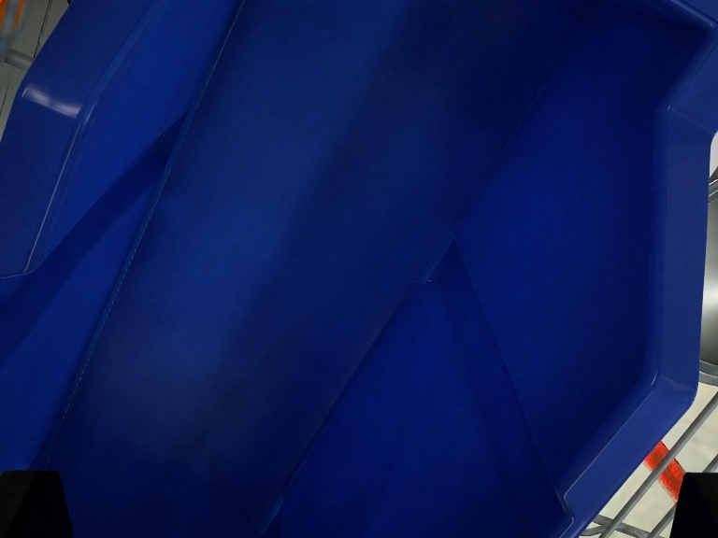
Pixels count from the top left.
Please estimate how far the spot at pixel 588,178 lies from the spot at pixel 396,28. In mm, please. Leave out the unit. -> 79
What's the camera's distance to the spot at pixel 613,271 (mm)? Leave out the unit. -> 179
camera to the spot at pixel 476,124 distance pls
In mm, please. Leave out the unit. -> 257
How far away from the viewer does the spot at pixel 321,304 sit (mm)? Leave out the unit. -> 286
